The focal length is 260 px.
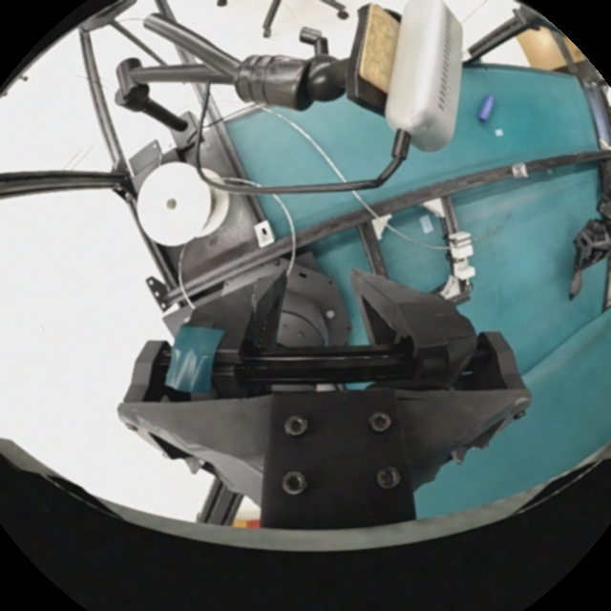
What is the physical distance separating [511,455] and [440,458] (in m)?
0.60

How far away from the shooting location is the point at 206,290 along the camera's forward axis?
1.299 feet

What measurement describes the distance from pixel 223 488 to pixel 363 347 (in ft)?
0.87

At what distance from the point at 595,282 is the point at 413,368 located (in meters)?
0.84

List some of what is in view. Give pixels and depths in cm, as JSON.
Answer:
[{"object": "reel", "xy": [170, 221], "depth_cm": 27.6}, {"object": "clamp", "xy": [455, 241], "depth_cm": 30.5}]

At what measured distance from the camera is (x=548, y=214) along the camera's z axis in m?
0.34

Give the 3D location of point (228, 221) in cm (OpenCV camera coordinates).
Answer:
(-11.3, -12.3, 35.6)

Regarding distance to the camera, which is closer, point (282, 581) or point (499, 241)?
point (282, 581)

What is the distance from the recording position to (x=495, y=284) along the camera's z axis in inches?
15.59

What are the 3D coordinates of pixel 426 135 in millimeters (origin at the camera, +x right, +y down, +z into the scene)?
(47, -66, 78)

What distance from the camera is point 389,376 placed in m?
0.09

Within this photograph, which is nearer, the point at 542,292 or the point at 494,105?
the point at 494,105

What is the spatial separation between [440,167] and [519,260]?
0.25 metres

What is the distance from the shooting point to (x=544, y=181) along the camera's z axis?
31.2 cm

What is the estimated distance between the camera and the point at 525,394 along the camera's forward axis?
64mm

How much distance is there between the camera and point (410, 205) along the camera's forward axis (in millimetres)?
311

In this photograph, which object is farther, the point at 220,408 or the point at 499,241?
the point at 499,241

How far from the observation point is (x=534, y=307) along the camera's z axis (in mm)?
417
